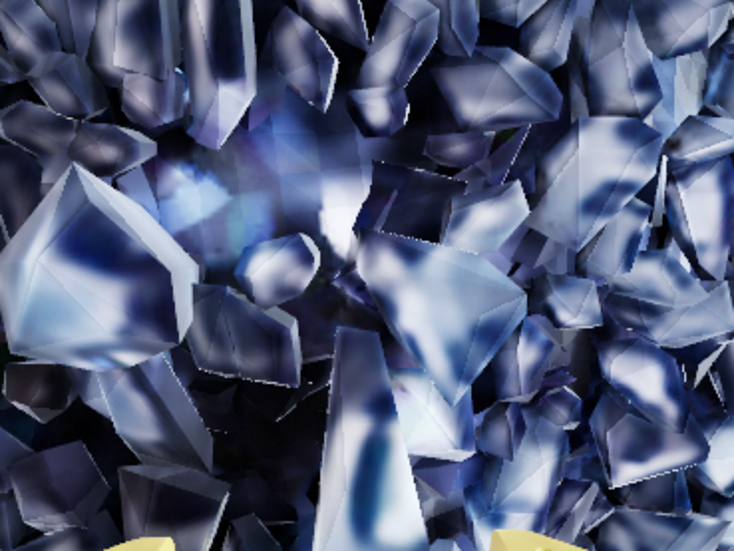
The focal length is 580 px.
In this image, the depth of pixel column 38, row 506 is roughly 4.3 inches.
Comparing pixel column 619, row 400 with pixel column 168, row 74, the object at greater depth is pixel column 619, row 400.
Pixel column 84, row 490 lies at a distance from pixel column 619, row 400 of about 5.0 inches.
The depth at pixel column 247, row 347 is 3.9 inches.
From where the picture was taken, pixel column 84, row 490 is about 4.4 inches away.
Relative to the camera, pixel column 428, row 386 sits at a depth of 4.2 inches.
The 3D distance between pixel column 168, row 74 and pixel column 247, row 347 comes to 1.9 inches.
In camera coordinates, pixel column 8, row 289 has a depth of 3.5 inches.
